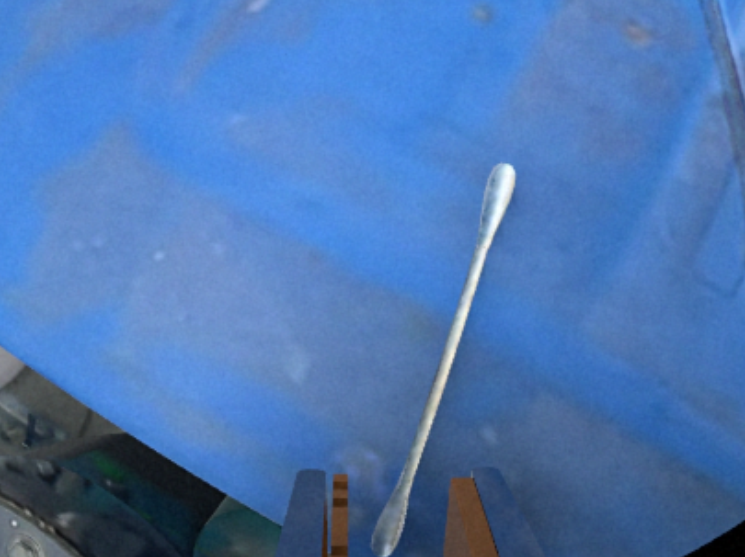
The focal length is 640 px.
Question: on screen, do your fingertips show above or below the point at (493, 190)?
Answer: below

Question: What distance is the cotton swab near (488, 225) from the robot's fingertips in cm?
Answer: 4.9

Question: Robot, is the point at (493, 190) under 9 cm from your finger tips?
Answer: yes

